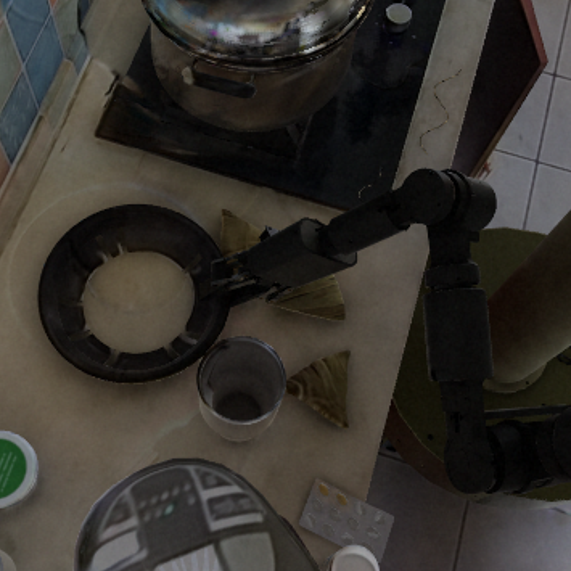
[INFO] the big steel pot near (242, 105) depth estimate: 1044 millimetres
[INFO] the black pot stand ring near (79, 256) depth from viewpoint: 1069 millimetres
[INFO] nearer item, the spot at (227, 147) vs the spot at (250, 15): the spot at (250, 15)
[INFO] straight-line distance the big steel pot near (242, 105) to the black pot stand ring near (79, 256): 305 millimetres
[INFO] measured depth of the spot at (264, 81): 997 millimetres
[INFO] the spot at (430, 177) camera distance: 808 millimetres
